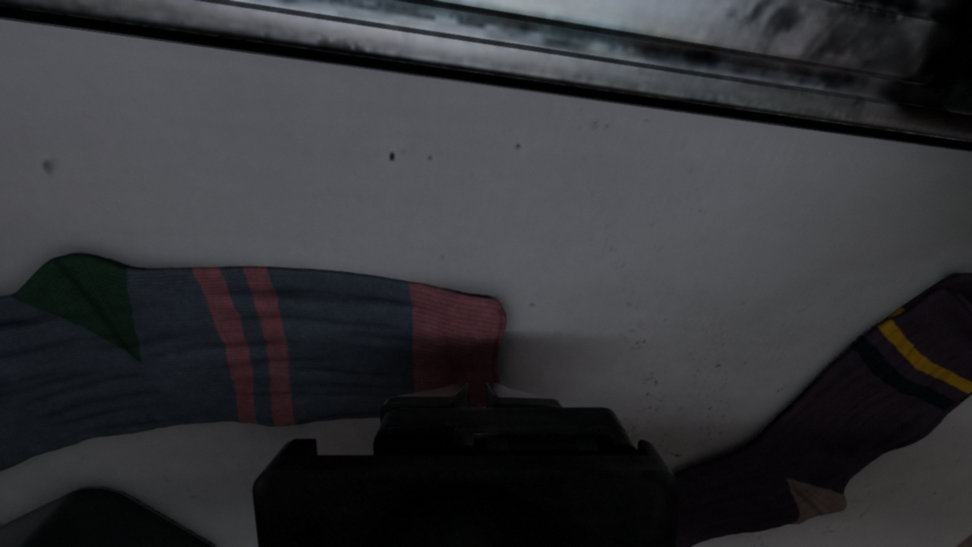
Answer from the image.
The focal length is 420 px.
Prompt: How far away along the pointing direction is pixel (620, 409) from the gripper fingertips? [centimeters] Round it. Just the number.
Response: 5

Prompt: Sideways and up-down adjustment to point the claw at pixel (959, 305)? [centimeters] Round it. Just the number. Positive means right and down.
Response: [27, -4]

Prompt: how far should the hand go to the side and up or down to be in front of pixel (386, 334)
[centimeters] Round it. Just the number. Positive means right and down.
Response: [-5, -3]

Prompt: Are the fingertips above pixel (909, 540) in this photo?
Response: yep

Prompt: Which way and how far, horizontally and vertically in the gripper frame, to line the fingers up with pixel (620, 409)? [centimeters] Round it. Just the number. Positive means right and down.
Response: [9, 3]

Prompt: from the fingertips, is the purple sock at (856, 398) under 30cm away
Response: yep

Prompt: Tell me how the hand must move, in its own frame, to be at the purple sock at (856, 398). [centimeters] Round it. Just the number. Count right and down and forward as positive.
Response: [24, 3, 6]

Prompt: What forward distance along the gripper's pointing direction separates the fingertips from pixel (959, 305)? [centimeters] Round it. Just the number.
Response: 4

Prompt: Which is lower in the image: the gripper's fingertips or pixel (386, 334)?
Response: the gripper's fingertips

